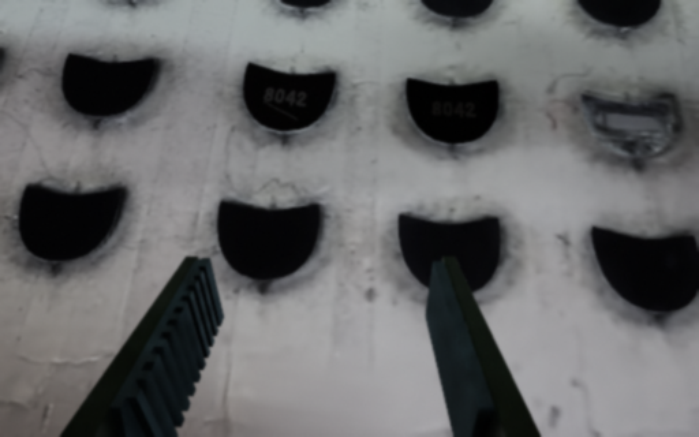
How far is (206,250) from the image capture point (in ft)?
0.64

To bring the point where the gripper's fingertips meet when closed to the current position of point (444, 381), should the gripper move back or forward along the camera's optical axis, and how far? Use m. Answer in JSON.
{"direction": "back", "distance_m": 0.019}

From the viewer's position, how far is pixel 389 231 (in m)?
0.20

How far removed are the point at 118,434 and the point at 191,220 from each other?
5.47 inches

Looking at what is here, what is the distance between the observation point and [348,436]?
17.1cm

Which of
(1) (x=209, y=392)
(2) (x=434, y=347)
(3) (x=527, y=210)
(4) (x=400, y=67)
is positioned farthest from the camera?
(4) (x=400, y=67)

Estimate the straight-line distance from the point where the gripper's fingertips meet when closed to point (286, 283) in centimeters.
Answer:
7.9

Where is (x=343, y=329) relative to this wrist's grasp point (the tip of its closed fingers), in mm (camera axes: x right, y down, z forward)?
(6, 33, 69)

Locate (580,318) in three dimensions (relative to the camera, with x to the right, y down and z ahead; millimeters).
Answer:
(114, 50, 184)

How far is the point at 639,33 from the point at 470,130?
13.0 centimetres

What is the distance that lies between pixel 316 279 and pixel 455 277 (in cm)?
10.1

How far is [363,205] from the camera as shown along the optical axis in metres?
0.20

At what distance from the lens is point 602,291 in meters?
0.19

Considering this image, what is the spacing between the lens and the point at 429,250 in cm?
19.1

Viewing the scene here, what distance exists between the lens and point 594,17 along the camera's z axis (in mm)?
229

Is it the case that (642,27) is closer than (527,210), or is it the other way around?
(527,210)

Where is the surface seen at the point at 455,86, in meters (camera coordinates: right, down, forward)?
(0.061, -0.076, 0.216)

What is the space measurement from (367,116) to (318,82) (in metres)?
0.04

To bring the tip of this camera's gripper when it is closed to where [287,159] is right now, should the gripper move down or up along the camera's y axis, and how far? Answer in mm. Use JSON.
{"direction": "up", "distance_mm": 55}

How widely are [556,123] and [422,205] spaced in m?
0.09

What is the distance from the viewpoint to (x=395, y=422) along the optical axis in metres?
0.17

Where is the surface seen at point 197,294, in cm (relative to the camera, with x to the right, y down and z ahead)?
(-4.1, 2.0, 10.0)

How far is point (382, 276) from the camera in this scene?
190 mm

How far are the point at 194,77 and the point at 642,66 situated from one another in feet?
0.88

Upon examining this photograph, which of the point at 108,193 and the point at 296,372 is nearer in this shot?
the point at 296,372

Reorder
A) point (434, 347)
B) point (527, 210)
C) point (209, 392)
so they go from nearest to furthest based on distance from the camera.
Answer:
1. point (434, 347)
2. point (209, 392)
3. point (527, 210)

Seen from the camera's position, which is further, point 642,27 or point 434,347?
point 642,27
